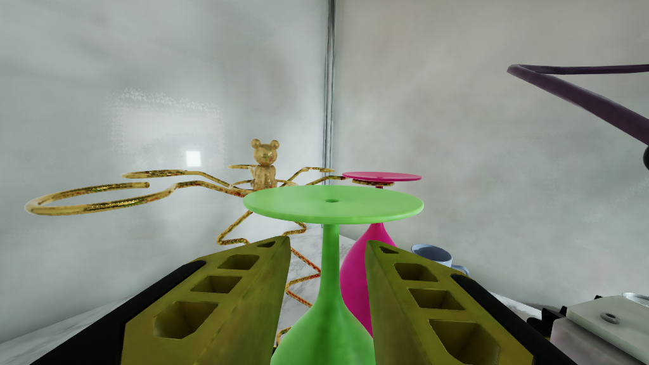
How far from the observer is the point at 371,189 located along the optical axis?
0.11 meters

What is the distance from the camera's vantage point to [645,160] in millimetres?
99

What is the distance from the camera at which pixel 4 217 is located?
0.31 metres

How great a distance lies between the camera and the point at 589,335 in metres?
0.09

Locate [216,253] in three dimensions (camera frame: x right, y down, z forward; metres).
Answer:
(-0.038, 0.025, 0.069)

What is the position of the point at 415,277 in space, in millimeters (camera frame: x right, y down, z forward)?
(32, 34, 69)

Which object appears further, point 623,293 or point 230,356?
point 623,293

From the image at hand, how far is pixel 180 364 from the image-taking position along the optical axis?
1.23 inches

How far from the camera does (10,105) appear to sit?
303 mm

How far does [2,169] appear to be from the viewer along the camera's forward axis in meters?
0.30

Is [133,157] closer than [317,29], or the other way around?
[133,157]

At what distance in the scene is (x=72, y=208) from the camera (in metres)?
0.08

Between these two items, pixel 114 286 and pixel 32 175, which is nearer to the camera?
pixel 32 175

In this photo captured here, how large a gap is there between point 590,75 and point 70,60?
0.98m

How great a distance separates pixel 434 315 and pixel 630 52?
0.69 metres

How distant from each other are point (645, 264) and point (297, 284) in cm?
69.9

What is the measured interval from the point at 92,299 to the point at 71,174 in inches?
10.00
